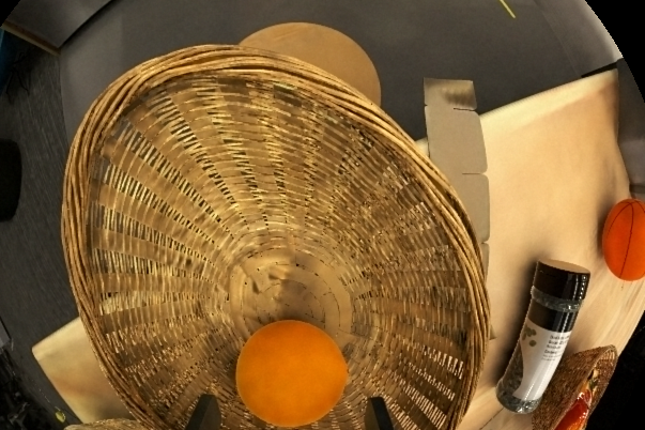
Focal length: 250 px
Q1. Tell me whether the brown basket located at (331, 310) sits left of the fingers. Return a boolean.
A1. false

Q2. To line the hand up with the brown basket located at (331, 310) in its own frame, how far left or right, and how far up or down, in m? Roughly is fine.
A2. right: 0.02 metres, up: 0.03 metres

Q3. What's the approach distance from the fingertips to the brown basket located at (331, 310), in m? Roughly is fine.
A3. approx. 0.04 metres

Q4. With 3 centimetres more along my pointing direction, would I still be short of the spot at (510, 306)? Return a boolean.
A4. true

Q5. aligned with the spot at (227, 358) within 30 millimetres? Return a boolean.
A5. false

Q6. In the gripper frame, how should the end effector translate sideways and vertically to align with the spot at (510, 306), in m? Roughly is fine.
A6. right: 0.17 metres, up: 0.02 metres

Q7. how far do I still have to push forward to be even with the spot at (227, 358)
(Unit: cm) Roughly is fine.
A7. approx. 3 centimetres

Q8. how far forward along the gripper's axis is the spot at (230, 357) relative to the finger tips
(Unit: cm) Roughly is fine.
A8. approx. 3 centimetres

